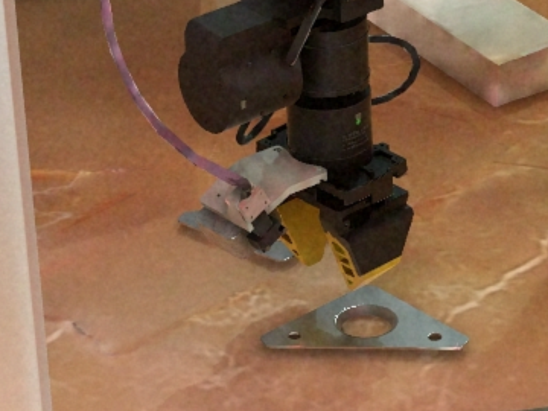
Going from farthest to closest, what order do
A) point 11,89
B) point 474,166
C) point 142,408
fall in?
point 474,166, point 142,408, point 11,89

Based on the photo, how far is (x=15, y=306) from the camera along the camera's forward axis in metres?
1.001

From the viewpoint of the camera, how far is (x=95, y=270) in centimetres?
172.9

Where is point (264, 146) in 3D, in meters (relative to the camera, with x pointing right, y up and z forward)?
(-0.007, 0.040, 1.615)

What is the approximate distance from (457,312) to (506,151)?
0.789ft

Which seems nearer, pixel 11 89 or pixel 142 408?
pixel 11 89

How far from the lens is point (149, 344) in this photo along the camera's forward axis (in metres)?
1.640

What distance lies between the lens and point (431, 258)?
172.9 centimetres

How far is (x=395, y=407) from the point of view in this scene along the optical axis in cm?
156.5

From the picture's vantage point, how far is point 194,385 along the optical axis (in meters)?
1.594

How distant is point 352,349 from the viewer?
5.338ft

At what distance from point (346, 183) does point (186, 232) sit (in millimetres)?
239

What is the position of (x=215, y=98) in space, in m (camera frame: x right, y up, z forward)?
(-0.037, 0.068, 1.507)

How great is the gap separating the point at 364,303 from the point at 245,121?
207 millimetres

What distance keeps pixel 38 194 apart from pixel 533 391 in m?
0.453

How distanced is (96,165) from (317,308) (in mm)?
286

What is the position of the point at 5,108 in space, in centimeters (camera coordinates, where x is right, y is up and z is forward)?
(-10.7, 3.9, 95.3)

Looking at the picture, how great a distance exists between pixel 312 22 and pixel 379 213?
164 mm

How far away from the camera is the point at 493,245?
68.56 inches

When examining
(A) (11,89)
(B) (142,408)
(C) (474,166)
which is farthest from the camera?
(C) (474,166)

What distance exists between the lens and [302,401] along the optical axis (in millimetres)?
1575

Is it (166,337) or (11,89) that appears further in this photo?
(166,337)
